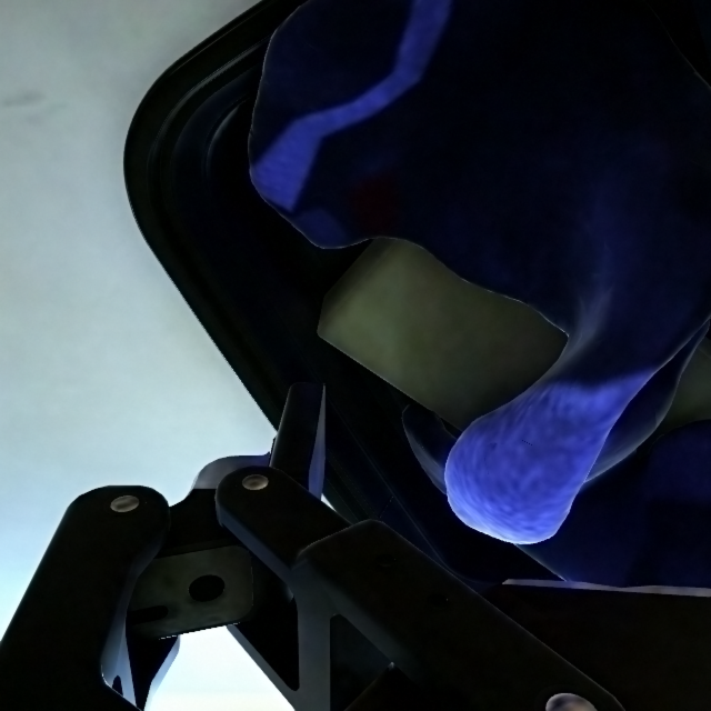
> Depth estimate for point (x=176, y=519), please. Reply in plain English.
From the lens, point (x=176, y=519) is about 11.4 centimeters away.
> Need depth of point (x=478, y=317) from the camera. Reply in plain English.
The camera sees point (x=478, y=317) at a depth of 21.5 centimeters.
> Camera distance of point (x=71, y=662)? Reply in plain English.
In camera coordinates, point (x=71, y=662) has a depth of 8.0 centimeters.
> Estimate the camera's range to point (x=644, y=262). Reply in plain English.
Point (x=644, y=262) appears at a camera distance of 13.9 centimeters.
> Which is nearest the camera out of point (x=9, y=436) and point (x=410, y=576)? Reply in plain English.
Between point (x=9, y=436) and point (x=410, y=576), the one closer to the camera is point (x=410, y=576).
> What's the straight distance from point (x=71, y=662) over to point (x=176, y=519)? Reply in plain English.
The distance separating point (x=71, y=662) and point (x=176, y=519) is roughly 3.4 centimeters.
